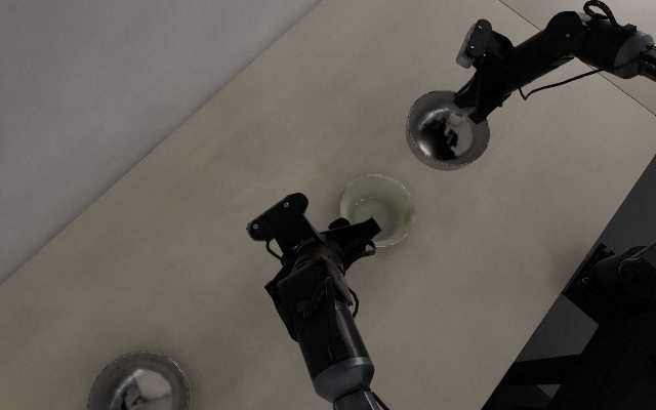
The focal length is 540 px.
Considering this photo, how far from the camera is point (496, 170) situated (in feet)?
3.300

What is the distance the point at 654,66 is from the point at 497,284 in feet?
1.436

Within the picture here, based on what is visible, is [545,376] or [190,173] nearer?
[190,173]

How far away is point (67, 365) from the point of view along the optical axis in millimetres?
819

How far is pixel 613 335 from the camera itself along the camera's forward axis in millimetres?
906

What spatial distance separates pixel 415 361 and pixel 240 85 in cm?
58.1

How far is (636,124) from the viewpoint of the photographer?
1.073 m

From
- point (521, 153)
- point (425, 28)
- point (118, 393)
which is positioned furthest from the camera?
point (425, 28)

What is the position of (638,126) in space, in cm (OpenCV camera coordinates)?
(61.5, -15.6, 107.2)

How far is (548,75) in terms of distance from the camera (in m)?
1.090

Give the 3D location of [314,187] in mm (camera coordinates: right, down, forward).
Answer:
(-24, -32, 956)

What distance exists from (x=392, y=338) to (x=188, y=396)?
330mm

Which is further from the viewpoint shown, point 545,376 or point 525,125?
point 545,376

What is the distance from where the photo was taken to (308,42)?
1.054 meters

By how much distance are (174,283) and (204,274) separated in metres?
0.049

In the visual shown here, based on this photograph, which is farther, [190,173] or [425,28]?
[425,28]

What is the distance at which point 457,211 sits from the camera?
970mm

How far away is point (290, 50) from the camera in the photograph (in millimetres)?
1044

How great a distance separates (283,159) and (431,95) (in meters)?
0.279

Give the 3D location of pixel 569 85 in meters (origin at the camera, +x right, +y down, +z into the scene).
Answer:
(0.486, -0.240, 1.087)

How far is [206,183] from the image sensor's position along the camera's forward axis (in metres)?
0.937

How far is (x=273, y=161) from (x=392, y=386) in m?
0.431

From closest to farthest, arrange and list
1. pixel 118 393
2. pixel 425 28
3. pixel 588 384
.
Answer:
pixel 118 393
pixel 588 384
pixel 425 28
